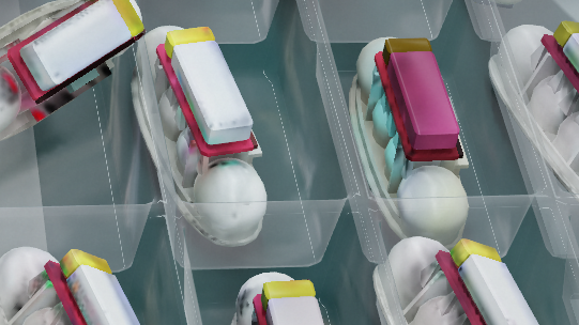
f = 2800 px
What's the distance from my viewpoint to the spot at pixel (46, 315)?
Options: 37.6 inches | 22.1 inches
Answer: 22.1 inches
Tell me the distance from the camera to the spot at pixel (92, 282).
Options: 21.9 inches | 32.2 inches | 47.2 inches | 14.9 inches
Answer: 21.9 inches
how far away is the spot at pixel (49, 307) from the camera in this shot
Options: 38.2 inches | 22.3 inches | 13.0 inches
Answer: 22.3 inches
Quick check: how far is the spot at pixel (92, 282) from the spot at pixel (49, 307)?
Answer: 0.6 inches.
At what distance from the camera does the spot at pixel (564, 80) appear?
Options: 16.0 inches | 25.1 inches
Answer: 25.1 inches
